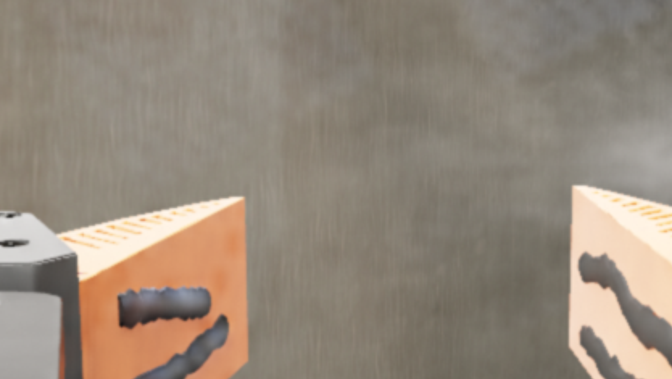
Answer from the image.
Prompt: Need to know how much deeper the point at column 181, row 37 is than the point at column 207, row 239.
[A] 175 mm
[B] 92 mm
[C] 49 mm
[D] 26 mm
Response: B

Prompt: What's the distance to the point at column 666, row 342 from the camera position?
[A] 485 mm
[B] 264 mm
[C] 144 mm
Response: C

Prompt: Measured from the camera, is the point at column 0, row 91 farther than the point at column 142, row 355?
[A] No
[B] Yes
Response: B

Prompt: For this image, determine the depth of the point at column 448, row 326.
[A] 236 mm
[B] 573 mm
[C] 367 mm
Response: C

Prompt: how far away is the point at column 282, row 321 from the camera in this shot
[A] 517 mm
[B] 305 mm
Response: B

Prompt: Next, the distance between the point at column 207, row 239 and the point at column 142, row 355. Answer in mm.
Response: 25 mm

